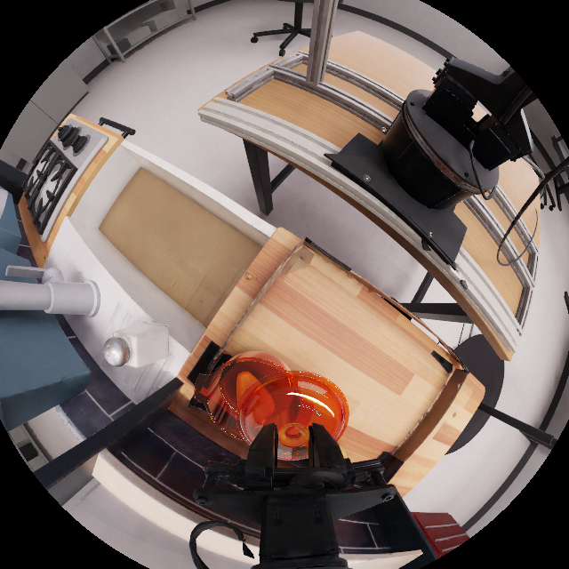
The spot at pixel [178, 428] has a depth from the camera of 0.179 metres.
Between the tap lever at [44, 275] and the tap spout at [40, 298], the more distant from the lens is the tap lever.
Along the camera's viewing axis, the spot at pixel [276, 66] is 0.224 metres out.
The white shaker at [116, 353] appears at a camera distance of 0.127 metres.
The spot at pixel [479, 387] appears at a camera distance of 0.202 metres.
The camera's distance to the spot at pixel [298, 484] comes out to 0.073 metres.
